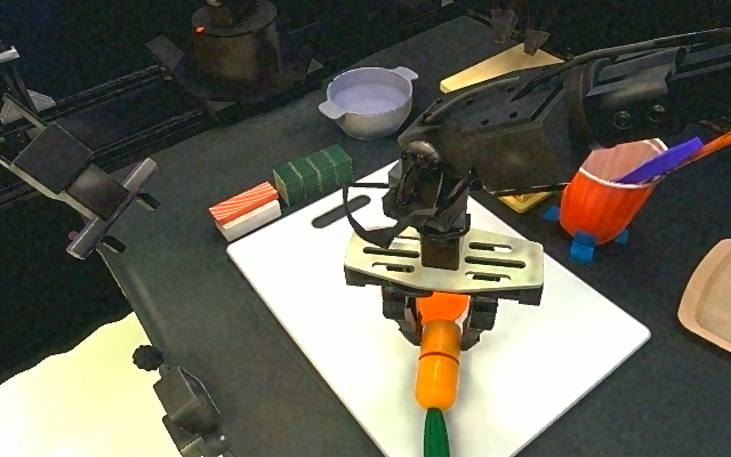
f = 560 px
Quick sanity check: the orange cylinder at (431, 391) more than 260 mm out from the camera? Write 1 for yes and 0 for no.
1
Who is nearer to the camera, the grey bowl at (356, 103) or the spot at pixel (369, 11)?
the grey bowl at (356, 103)
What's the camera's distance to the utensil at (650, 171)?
512 mm
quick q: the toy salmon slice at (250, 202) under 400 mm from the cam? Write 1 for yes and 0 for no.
0
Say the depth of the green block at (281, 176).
671 mm
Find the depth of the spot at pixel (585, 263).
605 mm
